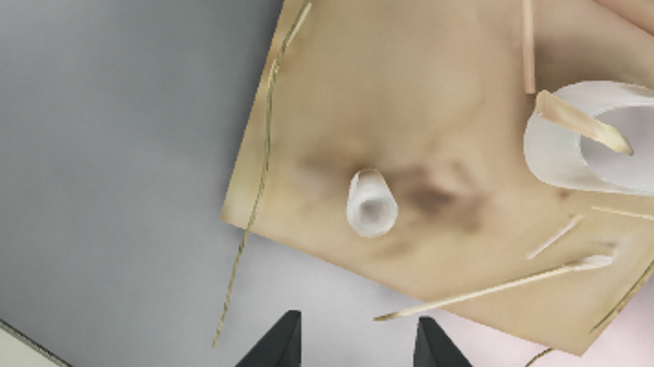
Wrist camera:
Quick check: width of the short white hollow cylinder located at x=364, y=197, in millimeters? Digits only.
15
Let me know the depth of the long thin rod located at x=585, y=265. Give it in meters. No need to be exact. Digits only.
0.19
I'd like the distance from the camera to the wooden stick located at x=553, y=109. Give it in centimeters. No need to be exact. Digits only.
9
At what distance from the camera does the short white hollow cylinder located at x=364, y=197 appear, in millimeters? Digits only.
145
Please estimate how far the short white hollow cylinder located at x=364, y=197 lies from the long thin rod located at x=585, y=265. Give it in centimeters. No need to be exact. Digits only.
10
